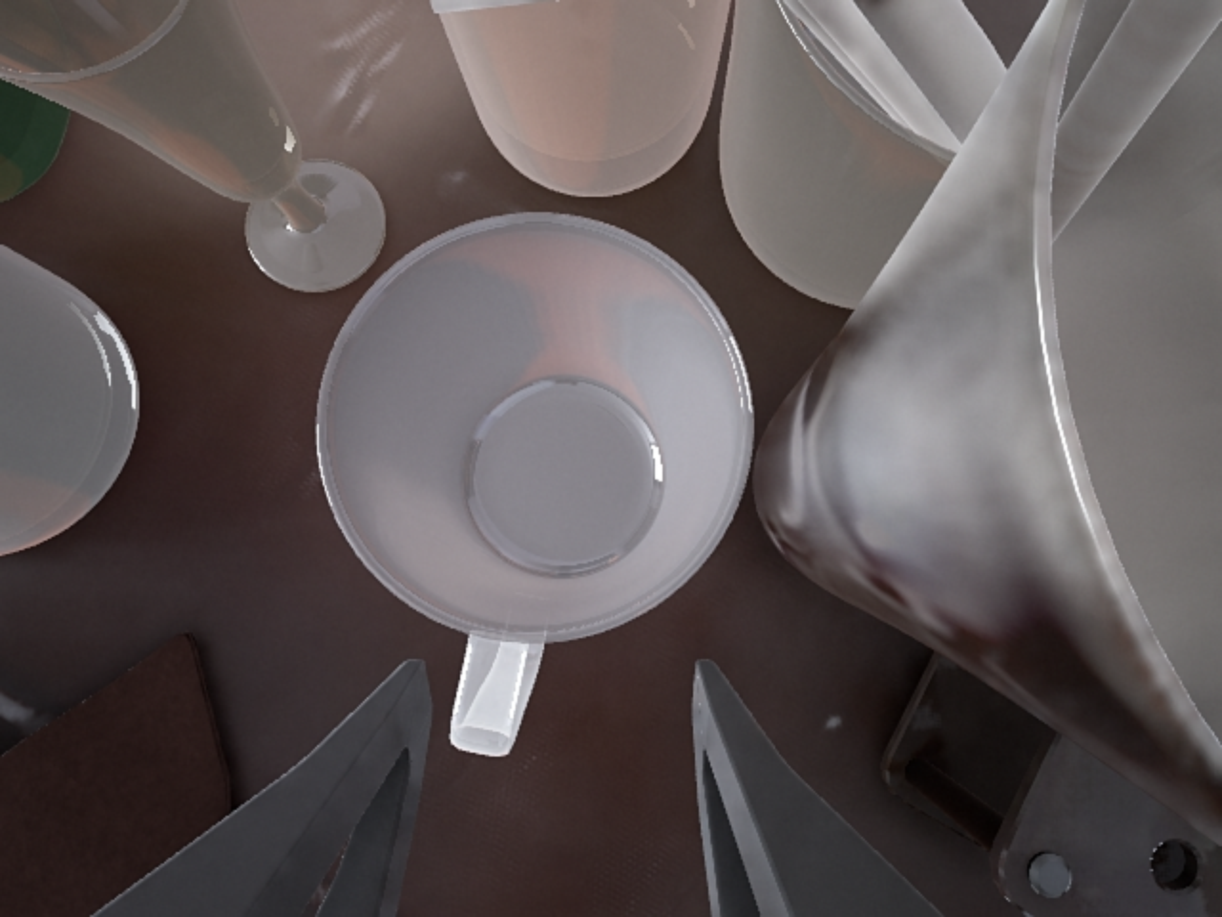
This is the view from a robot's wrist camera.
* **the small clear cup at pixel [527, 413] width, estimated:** 71 millimeters
